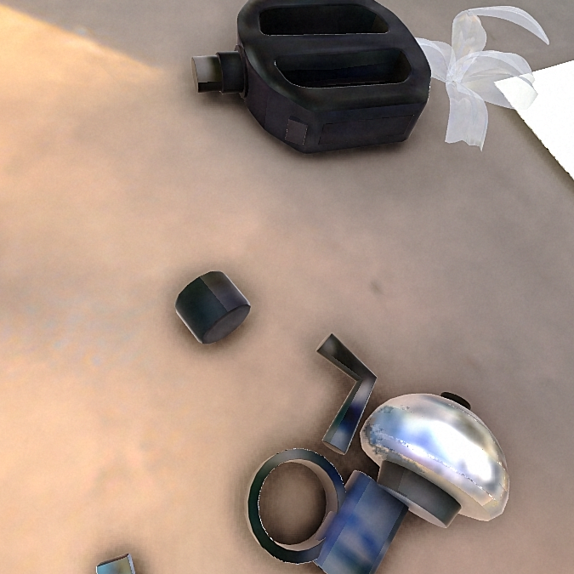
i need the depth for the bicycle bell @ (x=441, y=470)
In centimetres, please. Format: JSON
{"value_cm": 8.0}
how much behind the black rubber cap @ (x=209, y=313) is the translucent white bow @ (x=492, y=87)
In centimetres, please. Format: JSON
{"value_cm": 7.4}
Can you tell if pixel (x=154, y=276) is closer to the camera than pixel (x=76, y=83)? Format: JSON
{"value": true}
